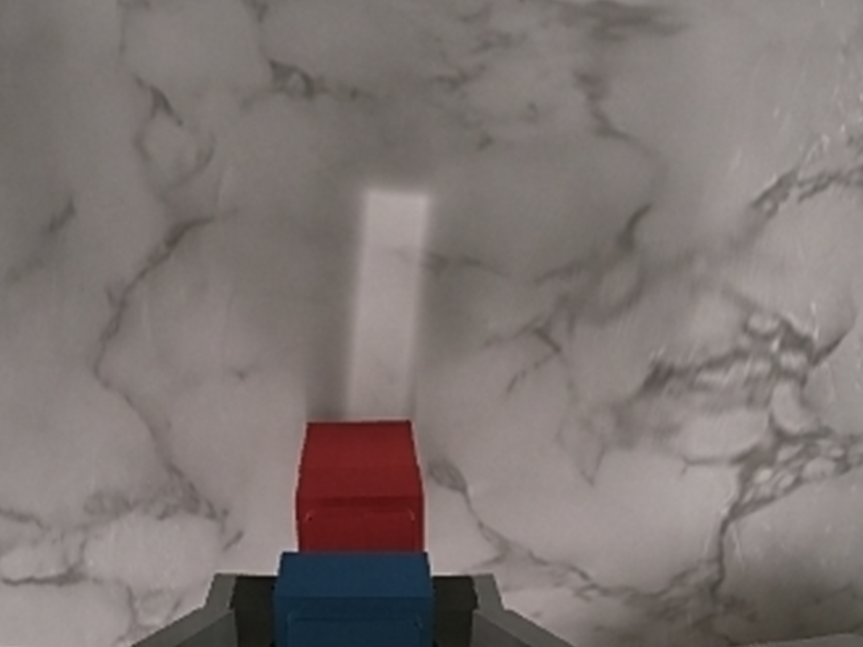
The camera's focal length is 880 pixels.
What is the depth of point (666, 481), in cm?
27.2
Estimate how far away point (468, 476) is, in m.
0.27
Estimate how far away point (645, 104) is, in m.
0.24
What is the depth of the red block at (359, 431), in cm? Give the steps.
Actual size ≈ 3.1 cm
Opposite edges: (306, 434), (411, 429)
Size in the image = √((411 - 306)² + (434 - 429)²) = 105 px
Depth = focal length × actual size / size in the image = 880 × 3.1 / 105 = 26.0 cm
